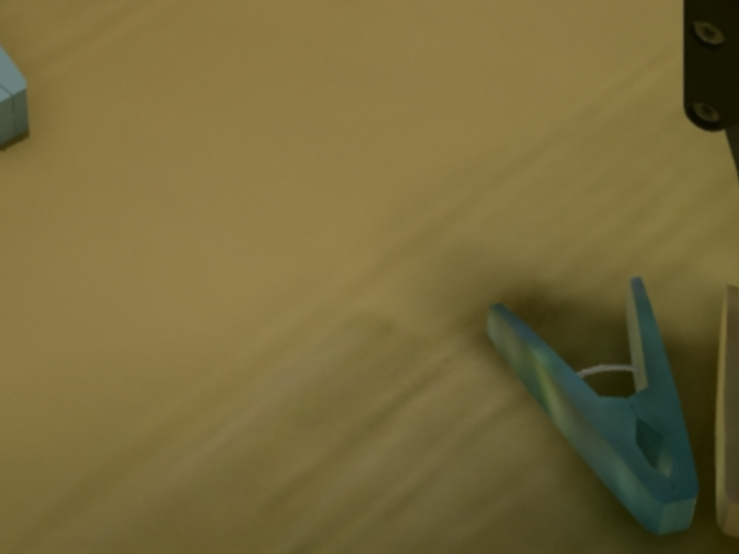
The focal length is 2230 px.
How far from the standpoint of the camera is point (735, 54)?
0.339m

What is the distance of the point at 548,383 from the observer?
400mm

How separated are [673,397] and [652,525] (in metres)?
0.025

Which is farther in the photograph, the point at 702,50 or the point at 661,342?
the point at 661,342

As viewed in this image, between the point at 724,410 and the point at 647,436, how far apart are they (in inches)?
0.58

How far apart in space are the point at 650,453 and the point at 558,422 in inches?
0.71

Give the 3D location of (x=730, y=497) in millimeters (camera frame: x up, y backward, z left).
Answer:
(-38, -380, -62)

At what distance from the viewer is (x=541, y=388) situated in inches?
15.88

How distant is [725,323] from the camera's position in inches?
16.21

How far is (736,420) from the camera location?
1.288 feet

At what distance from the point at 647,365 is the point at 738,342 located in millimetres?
19

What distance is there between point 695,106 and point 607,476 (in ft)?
0.237

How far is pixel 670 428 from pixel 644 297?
0.033 metres

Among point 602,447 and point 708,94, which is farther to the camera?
point 602,447

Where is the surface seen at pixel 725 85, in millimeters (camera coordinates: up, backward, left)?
(30, -346, -55)

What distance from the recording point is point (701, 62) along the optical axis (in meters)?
0.345

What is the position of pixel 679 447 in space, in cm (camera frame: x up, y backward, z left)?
(-3.0, -38.7, -5.4)

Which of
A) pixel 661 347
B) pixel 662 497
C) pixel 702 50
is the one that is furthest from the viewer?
pixel 661 347

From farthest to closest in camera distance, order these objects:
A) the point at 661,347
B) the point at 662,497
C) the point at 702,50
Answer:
the point at 661,347 > the point at 662,497 > the point at 702,50

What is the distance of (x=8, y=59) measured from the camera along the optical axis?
0.449 meters

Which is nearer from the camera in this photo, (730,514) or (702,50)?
(702,50)

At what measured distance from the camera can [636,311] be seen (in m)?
0.411

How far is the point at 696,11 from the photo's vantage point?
33.6cm
